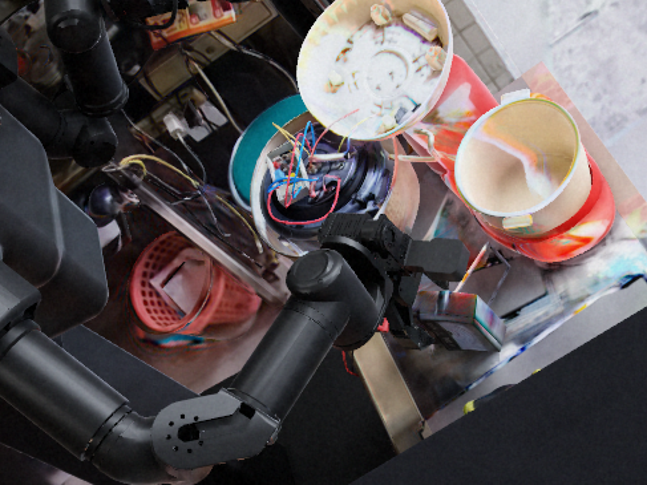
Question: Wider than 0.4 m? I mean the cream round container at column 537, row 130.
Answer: no

